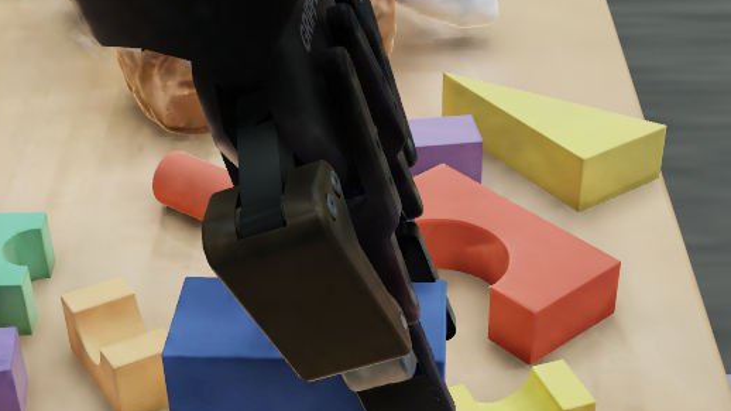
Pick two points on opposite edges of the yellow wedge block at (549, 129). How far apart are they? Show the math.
True size ≈ 6.2 cm
Opposite edges: (536, 184), (557, 98)
Apparent size = √((557 − 536)² + (184 − 98)²) = 89 px
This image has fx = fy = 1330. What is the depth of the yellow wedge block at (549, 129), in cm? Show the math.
Distance from the camera = focal length × true size ÷ apparent size = 1330 × 6.2 ÷ 89 = 92.7 cm
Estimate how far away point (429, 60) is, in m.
1.048
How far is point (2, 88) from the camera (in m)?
1.012
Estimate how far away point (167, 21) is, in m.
0.270
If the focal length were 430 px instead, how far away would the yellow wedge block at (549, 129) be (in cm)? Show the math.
Distance from the camera = focal length × true size ÷ apparent size = 430 × 6.2 ÷ 89 = 30.0 cm
